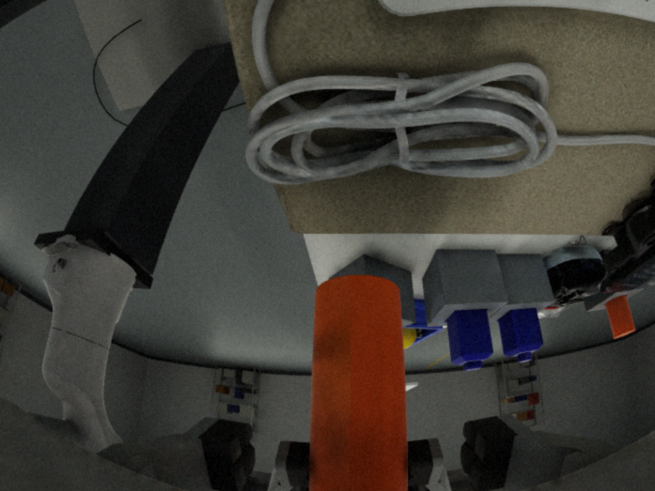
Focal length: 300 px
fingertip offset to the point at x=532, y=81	right 108 millimeters, up 169 millimeters, forward 42 millimeters
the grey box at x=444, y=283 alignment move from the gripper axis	right 109 millimeters, up 54 millimeters
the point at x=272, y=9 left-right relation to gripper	left
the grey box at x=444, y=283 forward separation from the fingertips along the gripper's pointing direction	278 millimeters
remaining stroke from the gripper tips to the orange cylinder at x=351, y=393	34 millimeters
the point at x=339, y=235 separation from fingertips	291 millimeters
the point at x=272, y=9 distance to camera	110 millimeters
